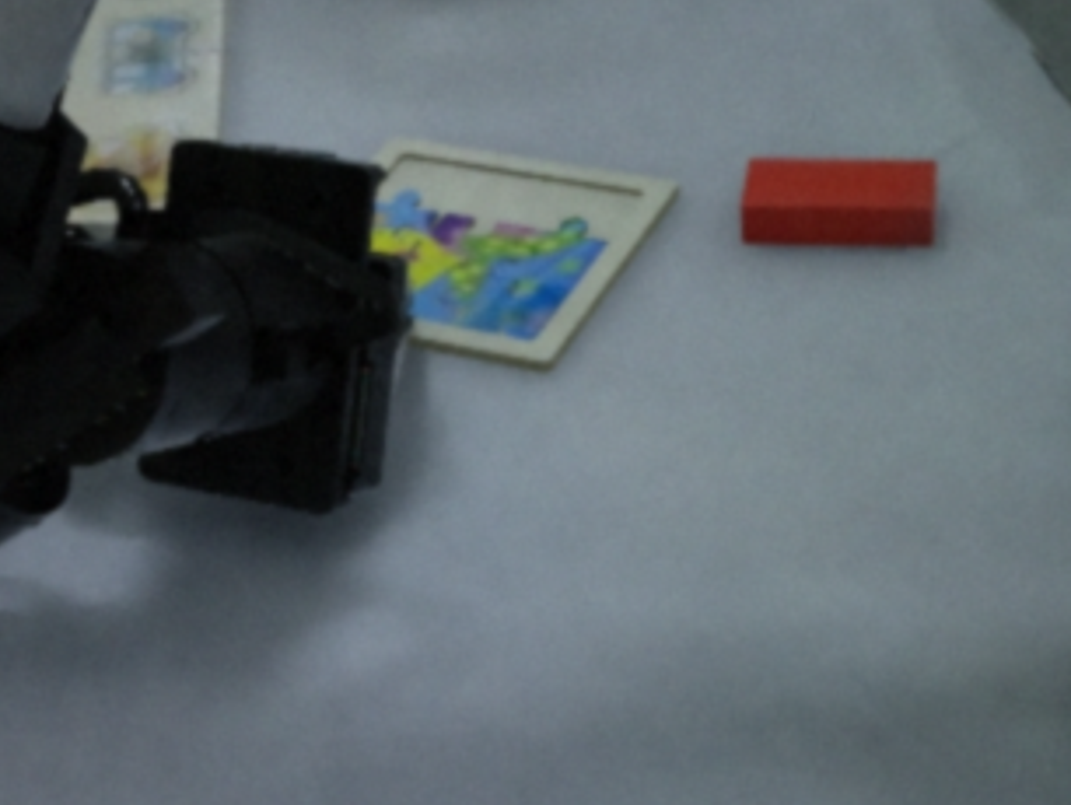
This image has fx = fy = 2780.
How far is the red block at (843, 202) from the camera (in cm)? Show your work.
Actual span: about 6.1 cm
Endpoints: (742, 200), (937, 204)
Span in the image = sqrt((937 - 742)^2 + (204 - 200)^2) = 195 px
Distance = focal length * actual span / span in the image = 2780 * 6.1 / 195 = 87.0 cm
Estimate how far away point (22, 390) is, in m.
0.699
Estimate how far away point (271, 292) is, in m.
0.748
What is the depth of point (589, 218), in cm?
92.0
